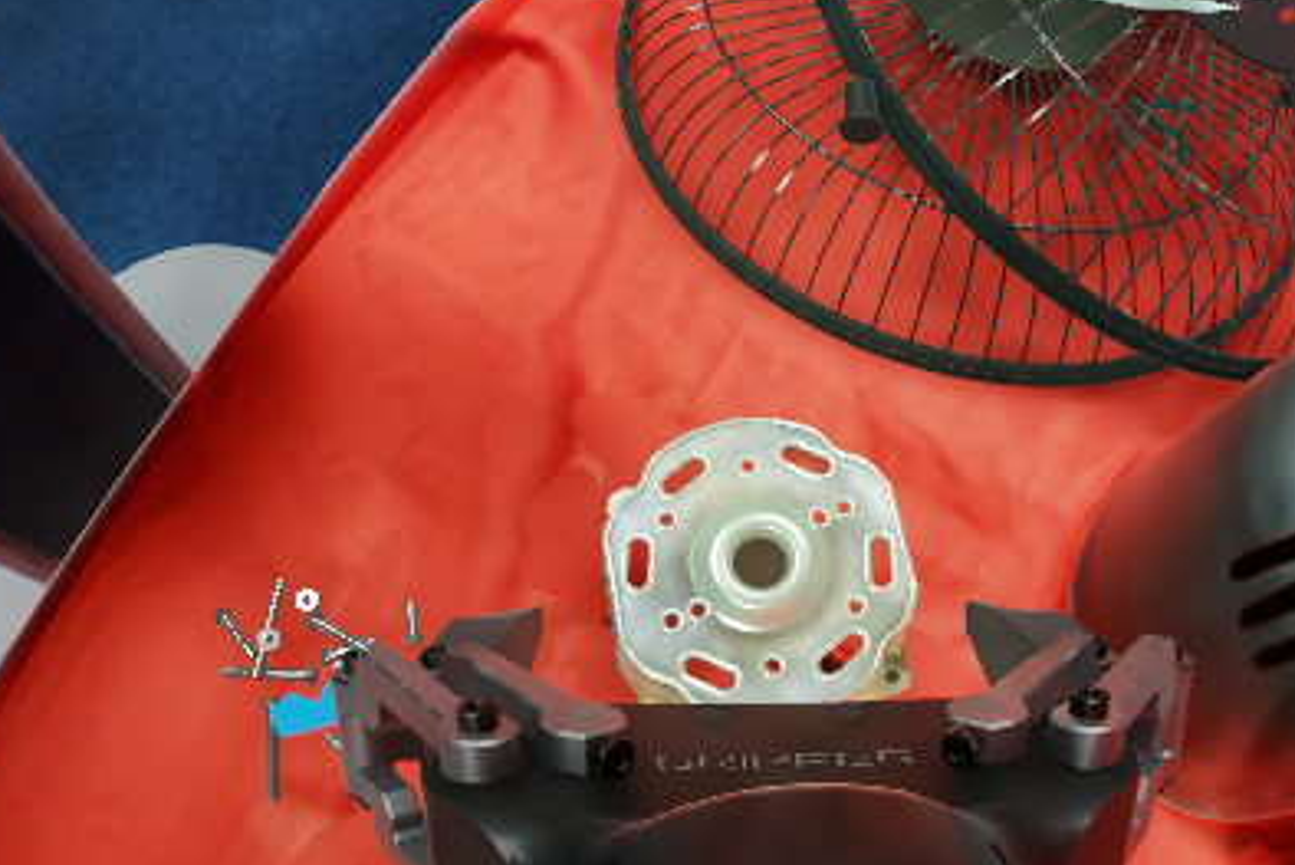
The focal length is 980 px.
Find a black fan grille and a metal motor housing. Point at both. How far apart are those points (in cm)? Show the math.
Black fan grille: pixel (872, 106), depth ≈ 22.4 cm
Metal motor housing: pixel (718, 564), depth ≈ 22.6 cm
Gap in the image plane ≈ 11.3 cm
Depth gap = 22.6 − 22.4 = 0.2 cm
Straight-line distance = √(gap in the image plane² + depth gap²) = √(11.3² + 0.2²) = 11.3 cm
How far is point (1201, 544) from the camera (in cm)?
17.8
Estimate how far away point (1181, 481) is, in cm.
19.7
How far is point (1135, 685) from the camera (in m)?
0.121
